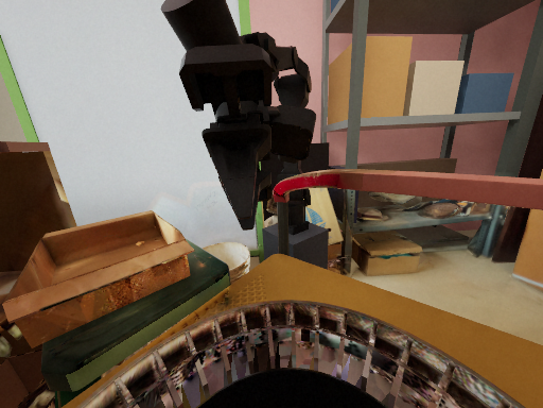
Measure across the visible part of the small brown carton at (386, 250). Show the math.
Actual size ≈ 25.8 cm
Edge pixels: (385, 231), (388, 274)
Size in the image = √((388 − 385)² + (274 − 231)²) = 43 px
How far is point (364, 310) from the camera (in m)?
0.278
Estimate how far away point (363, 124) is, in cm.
85.2
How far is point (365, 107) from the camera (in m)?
0.874
